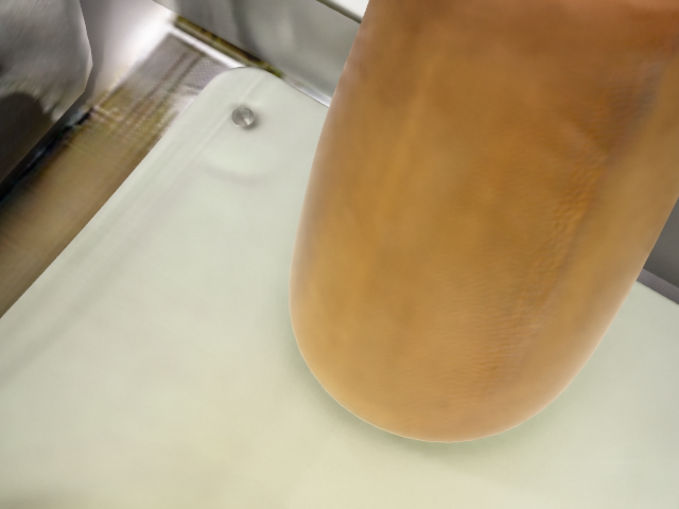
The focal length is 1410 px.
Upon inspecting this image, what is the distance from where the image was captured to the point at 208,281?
60.9cm

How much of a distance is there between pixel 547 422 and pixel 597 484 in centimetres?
3.2

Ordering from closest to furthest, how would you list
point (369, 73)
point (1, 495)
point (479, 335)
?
point (369, 73), point (479, 335), point (1, 495)

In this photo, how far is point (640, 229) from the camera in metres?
0.452

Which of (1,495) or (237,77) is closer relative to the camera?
(1,495)

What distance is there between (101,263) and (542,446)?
20.4cm

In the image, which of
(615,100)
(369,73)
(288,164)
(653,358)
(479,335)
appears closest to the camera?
(615,100)

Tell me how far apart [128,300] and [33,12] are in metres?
0.128

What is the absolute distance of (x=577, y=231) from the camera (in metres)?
0.436

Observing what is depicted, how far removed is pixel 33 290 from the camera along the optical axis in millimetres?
601

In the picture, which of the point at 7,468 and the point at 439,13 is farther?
the point at 7,468

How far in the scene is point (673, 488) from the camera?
574 mm

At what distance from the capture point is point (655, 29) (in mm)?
375

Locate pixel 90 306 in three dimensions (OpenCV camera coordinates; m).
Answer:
(-0.106, 0.022, 0.599)

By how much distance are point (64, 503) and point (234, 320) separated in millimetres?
105

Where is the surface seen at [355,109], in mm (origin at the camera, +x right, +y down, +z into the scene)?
(5, -46, 444)

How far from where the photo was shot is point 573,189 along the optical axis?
0.417 metres

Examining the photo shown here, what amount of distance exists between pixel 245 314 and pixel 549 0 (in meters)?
0.265

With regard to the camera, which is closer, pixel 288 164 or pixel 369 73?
pixel 369 73

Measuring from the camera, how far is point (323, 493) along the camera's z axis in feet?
1.847

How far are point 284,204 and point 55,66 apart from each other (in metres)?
0.118

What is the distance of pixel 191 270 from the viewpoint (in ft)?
2.005

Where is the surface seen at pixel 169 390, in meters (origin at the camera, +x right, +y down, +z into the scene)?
(-0.070, 0.056, 0.581)
